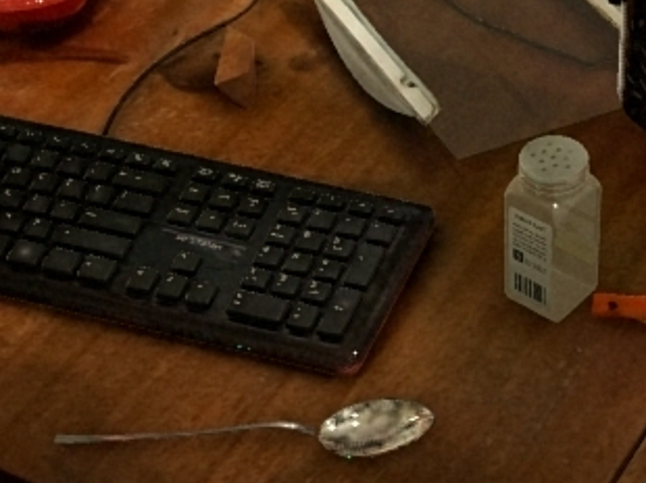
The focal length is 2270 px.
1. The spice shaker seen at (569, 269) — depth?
Approx. 1.3 m.
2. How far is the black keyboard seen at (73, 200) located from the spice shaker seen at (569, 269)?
Approx. 0.3 m.
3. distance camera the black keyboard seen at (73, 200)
Approx. 1.4 m.
